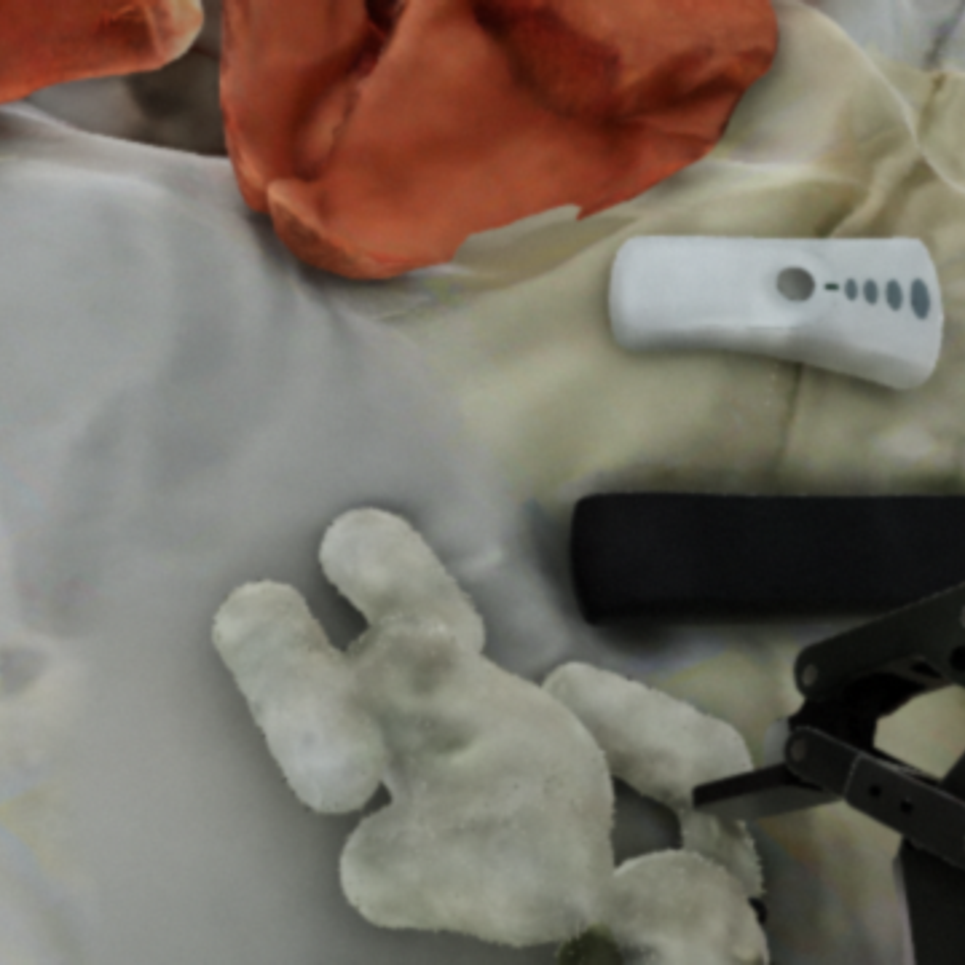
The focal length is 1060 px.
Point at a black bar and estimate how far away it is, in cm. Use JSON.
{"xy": [950, 540], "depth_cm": 40.0}
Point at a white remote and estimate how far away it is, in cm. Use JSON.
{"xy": [658, 290], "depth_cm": 41.9}
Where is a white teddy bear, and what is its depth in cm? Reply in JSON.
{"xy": [390, 700], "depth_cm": 29.9}
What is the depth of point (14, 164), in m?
0.443
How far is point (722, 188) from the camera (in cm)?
46.6
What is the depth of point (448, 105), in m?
0.464
